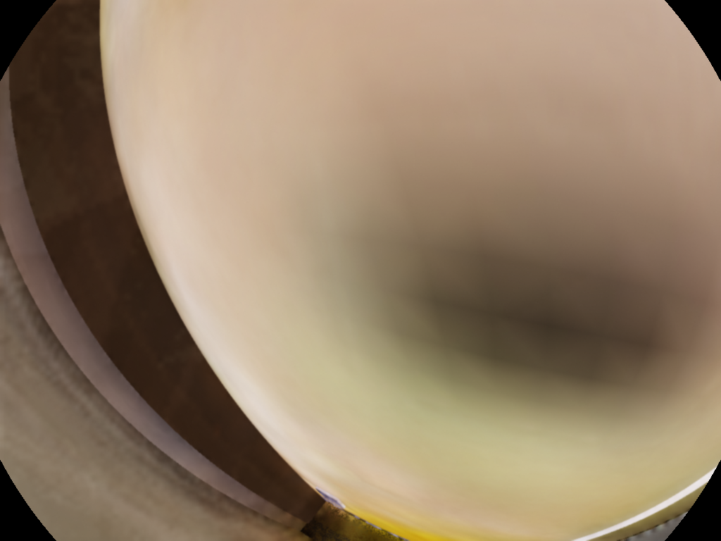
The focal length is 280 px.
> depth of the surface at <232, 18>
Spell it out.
seventy-one millimetres
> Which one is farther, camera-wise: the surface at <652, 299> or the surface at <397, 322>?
the surface at <397, 322>
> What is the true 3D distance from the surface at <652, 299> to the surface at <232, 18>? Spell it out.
one hundred seventy-four millimetres
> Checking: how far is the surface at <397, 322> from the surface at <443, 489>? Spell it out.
one hundred ninety-one millimetres
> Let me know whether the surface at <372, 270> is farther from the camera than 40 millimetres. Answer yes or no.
yes
